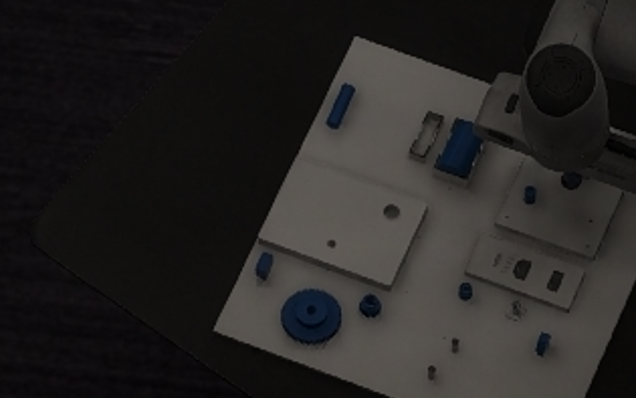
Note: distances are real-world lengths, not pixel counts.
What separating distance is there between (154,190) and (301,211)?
16.2cm

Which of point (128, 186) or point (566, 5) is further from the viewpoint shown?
point (128, 186)

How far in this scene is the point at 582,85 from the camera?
13.715 feet

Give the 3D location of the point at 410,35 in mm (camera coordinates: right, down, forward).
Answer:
(100, -176, 4604)

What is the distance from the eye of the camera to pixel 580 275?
14.584 feet

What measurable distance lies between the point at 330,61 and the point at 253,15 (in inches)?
4.01

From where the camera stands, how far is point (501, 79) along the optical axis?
4350mm

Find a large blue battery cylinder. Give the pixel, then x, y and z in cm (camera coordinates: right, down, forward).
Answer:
[459,154], at (14.9, -4.7, 448.8)

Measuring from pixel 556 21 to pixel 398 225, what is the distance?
0.35m

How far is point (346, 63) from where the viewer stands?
4.58 meters

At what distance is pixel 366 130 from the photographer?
178.78 inches

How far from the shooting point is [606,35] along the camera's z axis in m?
4.23

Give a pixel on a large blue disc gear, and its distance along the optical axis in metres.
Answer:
(309, 312), 4.432 metres

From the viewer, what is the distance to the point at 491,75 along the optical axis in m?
4.58

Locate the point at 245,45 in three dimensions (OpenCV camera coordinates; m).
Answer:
(-0.078, -0.166, 4.601)

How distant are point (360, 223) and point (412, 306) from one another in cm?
10.7

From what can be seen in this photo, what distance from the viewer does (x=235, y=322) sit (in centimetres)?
443.4

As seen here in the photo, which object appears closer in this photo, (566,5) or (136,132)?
(566,5)
